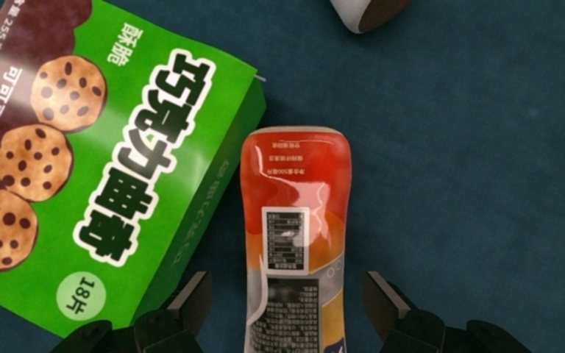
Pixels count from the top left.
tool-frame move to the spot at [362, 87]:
0.06 m right / 0.13 m up / 0.04 m forward
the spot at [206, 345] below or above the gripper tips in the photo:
Below
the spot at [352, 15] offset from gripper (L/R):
0.04 m right
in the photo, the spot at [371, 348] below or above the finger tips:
Below
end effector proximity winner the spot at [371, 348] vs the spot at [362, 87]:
The spot at [371, 348]
